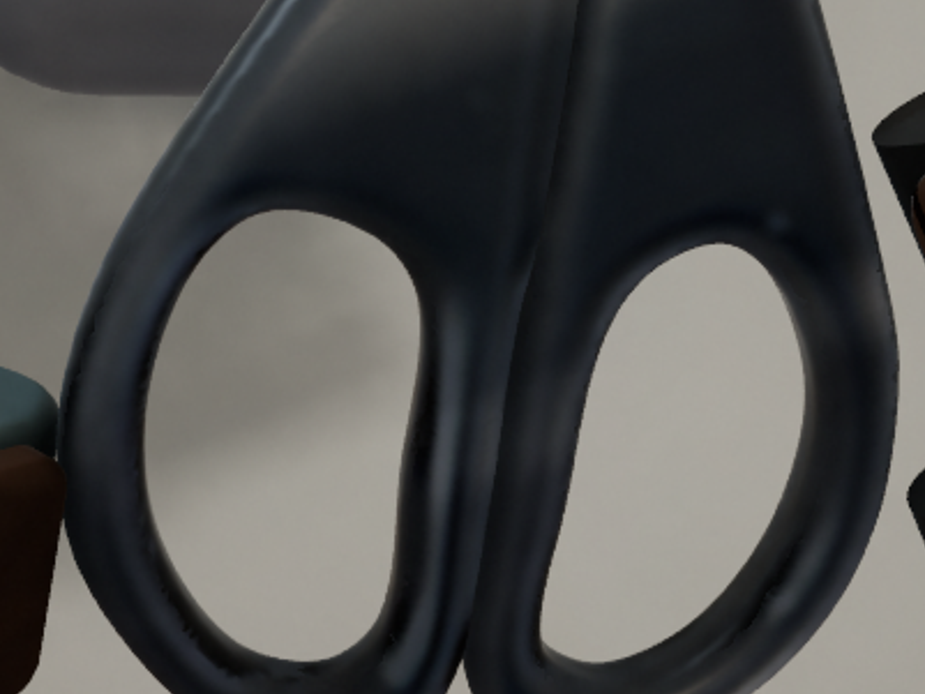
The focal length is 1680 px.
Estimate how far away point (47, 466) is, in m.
0.110
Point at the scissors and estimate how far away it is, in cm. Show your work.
Location: (547, 151)
Edges: (131, 205), (869, 205)
Apparent size = 869 - 131 = 738 px
Actual size ≈ 4.9 cm
Distance from the camera = focal length * actual size / apparent size = 1680 * 4.9 / 738 = 11.2 cm
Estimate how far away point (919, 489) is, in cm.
12.1
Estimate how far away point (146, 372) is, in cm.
11.2
